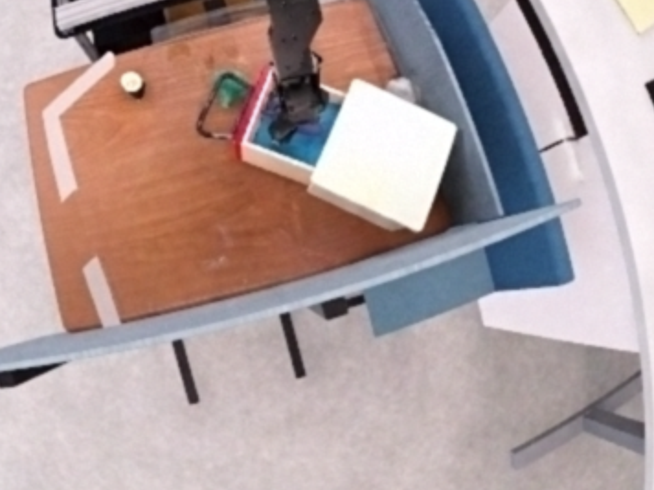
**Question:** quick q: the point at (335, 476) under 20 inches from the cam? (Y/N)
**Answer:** N

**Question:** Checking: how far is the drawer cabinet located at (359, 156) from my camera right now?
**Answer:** 21.5 inches

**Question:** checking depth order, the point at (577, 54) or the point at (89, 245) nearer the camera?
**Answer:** The point at (89, 245)

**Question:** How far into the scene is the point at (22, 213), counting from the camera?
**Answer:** 45.7 inches

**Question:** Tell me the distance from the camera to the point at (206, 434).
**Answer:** 48.2 inches

